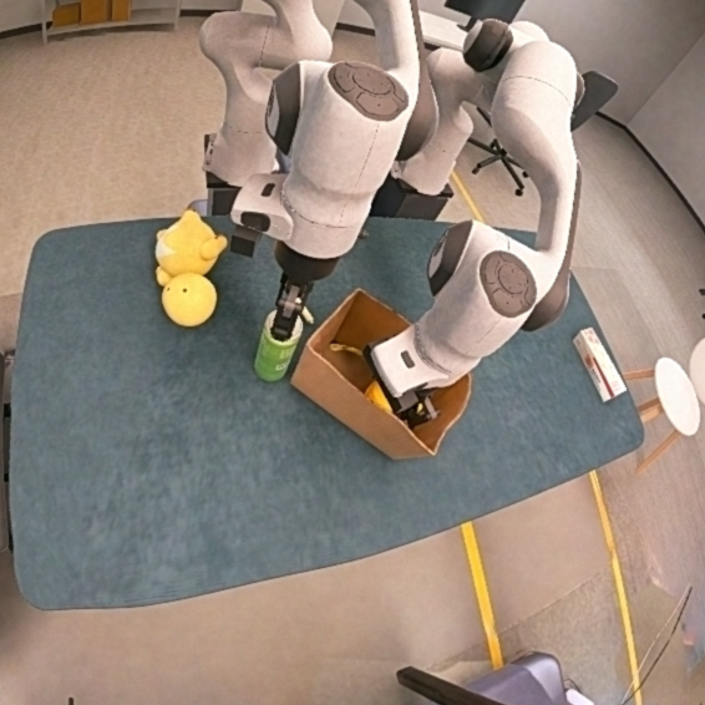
1. Estimate the extra distance from the camera to the yellow plush toy at <179, 255> compared with pixel <168, 536>. Roughly is fine.
12 cm
2. From this vantage point, how far off is pixel <427, 517>? Roughly is fine.
67 cm
3. Can you tell how far pixel <65, 376> is from the camera? Roughly is fine.
58 cm
